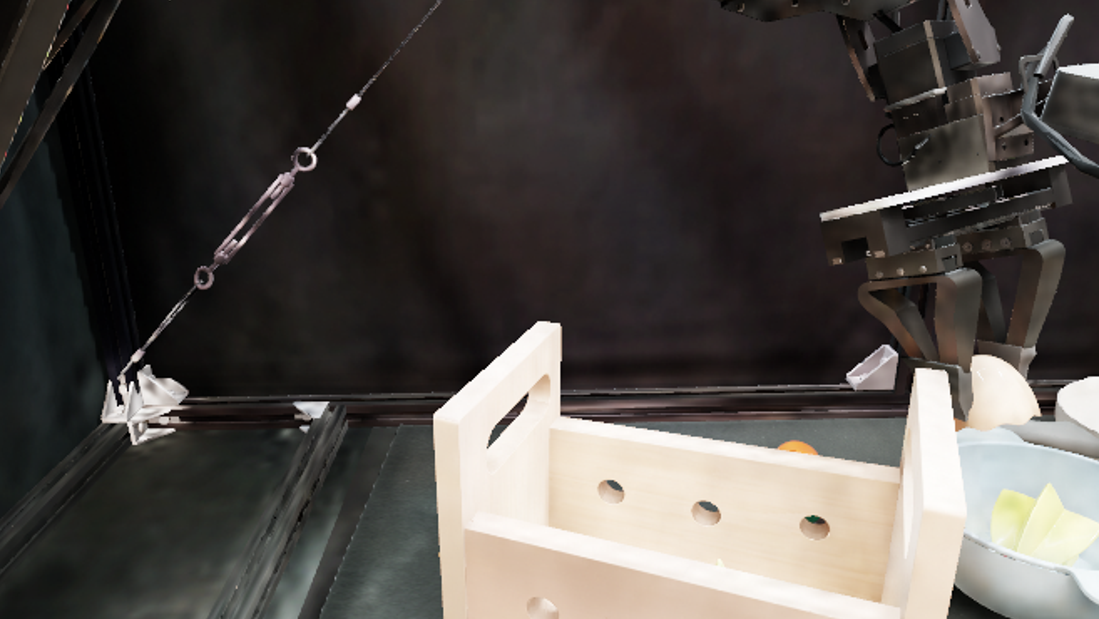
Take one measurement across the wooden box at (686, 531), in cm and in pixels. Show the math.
Real size ~ 20.2 cm
Edge pixels: (436, 500), (956, 565)
Size in pixels = sqrt((956 - 436)**2 + (565 - 500)**2) = 524 px
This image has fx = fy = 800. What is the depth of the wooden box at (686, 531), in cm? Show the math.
Distance from the camera = focal length * real size / size in pixels = 800 * 20.2 / 524 = 30.8 cm
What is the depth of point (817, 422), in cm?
60.0
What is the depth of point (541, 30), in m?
0.539
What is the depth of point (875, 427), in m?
0.589
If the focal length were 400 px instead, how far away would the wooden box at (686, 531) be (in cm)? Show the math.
Distance from the camera = focal length * real size / size in pixels = 400 * 20.2 / 524 = 15.4 cm
